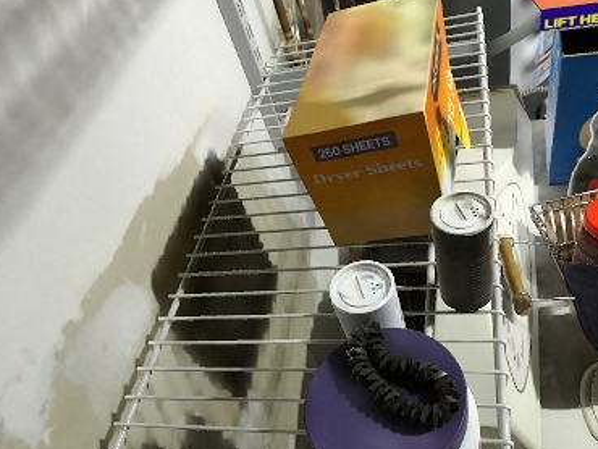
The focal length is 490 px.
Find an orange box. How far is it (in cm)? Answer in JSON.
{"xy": [366, 68], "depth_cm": 37.9}
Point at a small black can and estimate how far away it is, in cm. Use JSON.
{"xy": [464, 273], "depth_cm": 34.1}
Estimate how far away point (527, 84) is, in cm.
110.4
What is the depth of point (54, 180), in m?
0.372
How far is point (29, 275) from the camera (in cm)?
34.9
